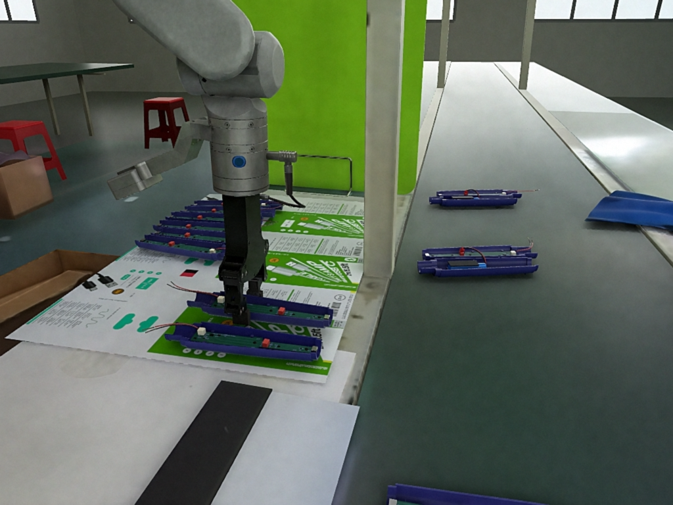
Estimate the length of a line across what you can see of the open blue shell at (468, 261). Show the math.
Physical size ~ 16.8 cm
Edge pixels: (417, 263), (531, 260)
Size in pixels = sqrt((531 - 417)**2 + (263 - 260)**2) = 114 px
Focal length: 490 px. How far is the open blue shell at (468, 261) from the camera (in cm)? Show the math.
Distance = focal length * physical size / size in pixels = 490 * 16.8 / 114 = 72.2 cm
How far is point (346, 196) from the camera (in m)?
1.021
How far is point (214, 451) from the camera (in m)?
0.405
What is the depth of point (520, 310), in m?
0.619
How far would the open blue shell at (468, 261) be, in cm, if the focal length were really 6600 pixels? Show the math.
Distance = focal length * physical size / size in pixels = 6600 * 16.8 / 114 = 972.6 cm
